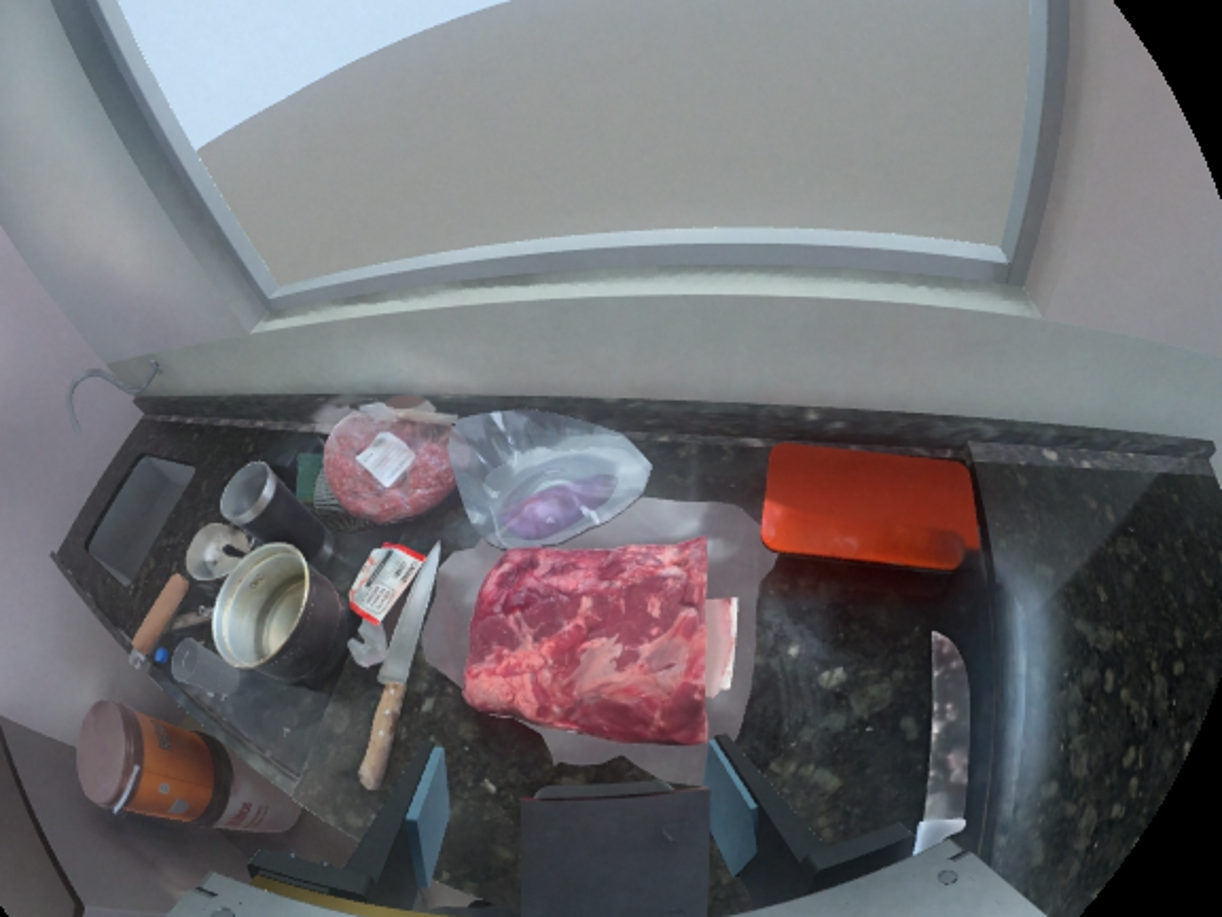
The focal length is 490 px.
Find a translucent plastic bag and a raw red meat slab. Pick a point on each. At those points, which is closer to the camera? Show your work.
Translucent plastic bag: at (541, 505), depth ≈ 55.6 cm
Raw red meat slab: at (549, 644), depth ≈ 45.2 cm
Compare the depths: 45.2 < 55.6
Answer: raw red meat slab
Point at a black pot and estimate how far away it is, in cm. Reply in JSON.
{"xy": [278, 589], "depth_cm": 63.5}
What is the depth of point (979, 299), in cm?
38.0
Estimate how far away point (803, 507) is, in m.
0.493
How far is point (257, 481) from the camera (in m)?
0.655
